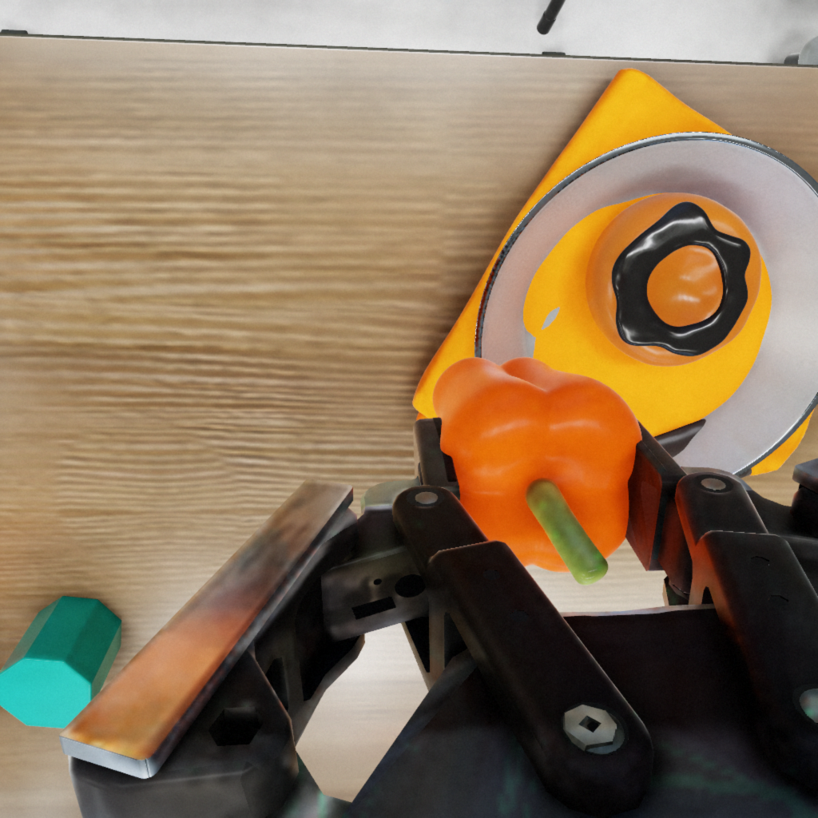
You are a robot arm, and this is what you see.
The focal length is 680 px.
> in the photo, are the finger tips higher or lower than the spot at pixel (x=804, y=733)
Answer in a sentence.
In the photo, the finger tips appear higher than the spot at pixel (x=804, y=733).
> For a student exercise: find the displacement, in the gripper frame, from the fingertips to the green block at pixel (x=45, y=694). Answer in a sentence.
The TCP reaches the green block at pixel (x=45, y=694) after a tool-frame translation of 6.9 inches left, 5.7 inches down and 2.9 inches forward.
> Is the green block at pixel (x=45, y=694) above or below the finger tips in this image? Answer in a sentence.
The green block at pixel (x=45, y=694) appears below the finger tips in the image.
